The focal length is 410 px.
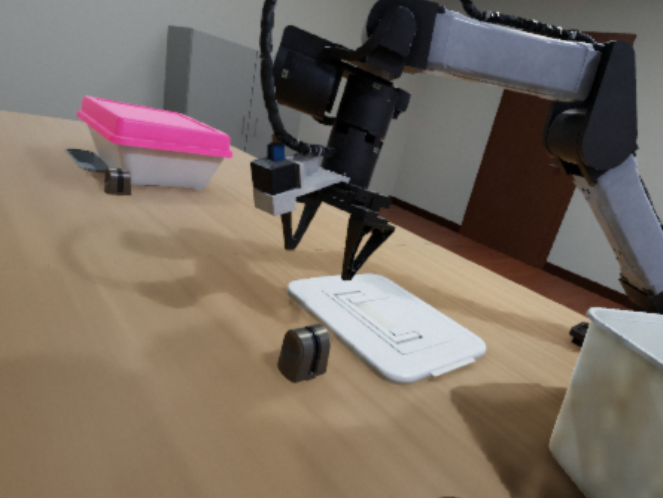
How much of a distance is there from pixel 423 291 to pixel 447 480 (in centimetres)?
40.1

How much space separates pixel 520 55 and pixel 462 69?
6.2 centimetres

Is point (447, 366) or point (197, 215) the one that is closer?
point (447, 366)

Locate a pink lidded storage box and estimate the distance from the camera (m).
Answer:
(172, 164), 0.953 m

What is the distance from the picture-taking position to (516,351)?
0.544 metres

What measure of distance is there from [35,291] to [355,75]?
41.0cm

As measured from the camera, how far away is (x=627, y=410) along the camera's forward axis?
0.919 ft

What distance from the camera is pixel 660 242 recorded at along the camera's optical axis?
0.465 m

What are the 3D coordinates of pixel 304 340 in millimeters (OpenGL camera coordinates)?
(-23, -88, -392)

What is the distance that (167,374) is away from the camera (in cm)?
38.8

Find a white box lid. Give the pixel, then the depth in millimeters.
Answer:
(394,354), 463 millimeters

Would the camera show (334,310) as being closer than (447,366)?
No

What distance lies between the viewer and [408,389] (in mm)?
419

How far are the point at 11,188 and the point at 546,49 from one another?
84.9cm

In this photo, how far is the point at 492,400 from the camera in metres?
0.425

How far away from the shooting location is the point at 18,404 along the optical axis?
13.18 inches

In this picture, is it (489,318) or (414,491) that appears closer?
(414,491)

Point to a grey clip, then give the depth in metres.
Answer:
(301,351), 0.392 metres

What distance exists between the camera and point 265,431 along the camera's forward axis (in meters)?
0.338

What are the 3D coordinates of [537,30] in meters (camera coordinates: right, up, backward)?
(0.218, 0.229, -0.416)
